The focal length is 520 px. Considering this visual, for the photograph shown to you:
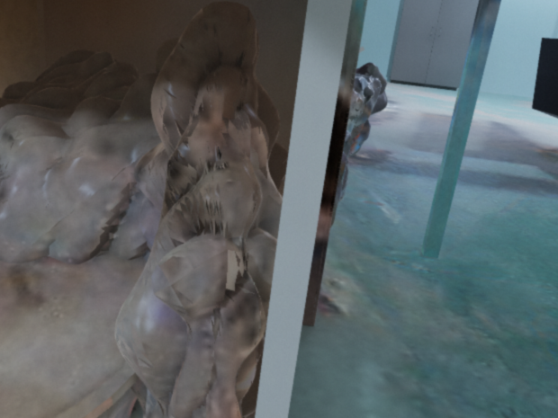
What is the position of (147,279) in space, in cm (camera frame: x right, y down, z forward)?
(-10.0, 5.2, 38.7)

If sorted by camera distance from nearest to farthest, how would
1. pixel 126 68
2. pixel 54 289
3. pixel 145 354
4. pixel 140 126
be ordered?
pixel 145 354 < pixel 54 289 < pixel 140 126 < pixel 126 68

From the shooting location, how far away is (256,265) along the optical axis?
382 millimetres

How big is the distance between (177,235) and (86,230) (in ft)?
0.61

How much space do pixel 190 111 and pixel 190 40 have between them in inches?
2.20

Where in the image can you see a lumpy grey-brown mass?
(16, 197)

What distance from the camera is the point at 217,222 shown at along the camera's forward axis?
0.37 meters

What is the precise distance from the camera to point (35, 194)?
52.0cm

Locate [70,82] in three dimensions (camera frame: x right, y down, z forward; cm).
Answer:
(-27.3, -16.5, 67.5)

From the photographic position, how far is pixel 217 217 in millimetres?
372

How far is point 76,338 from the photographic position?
0.45m

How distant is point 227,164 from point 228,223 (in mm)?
46

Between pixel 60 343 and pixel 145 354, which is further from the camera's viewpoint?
pixel 60 343

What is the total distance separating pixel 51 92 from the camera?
23.90 inches

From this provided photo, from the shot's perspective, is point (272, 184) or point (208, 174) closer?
point (208, 174)

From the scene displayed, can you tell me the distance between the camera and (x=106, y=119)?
54.7 centimetres

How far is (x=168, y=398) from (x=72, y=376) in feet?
0.28

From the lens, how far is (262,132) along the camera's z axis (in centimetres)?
41.9
